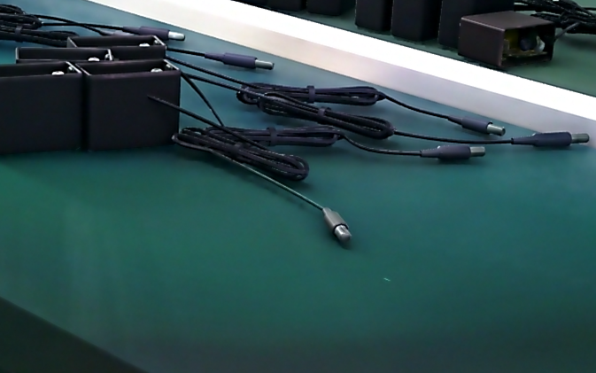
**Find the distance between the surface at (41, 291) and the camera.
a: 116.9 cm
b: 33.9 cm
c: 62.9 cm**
c

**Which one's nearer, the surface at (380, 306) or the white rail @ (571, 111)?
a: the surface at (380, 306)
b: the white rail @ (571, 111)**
a

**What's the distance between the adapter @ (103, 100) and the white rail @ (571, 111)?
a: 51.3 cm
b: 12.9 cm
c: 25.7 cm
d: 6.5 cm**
c

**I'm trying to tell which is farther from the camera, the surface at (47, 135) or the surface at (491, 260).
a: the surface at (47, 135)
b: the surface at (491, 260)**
a

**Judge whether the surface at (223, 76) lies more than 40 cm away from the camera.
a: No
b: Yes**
b

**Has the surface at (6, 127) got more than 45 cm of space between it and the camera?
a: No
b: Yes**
b

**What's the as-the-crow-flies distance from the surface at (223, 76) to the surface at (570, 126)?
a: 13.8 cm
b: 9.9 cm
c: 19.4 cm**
c

